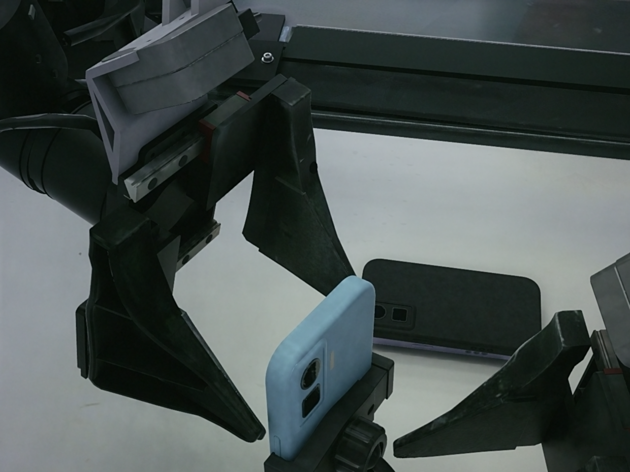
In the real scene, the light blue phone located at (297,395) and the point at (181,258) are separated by 10 centimeters, point to point.
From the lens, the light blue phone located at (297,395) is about 33 centimeters away.
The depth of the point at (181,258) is 39 centimeters.
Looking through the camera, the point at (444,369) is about 62 centimeters away.
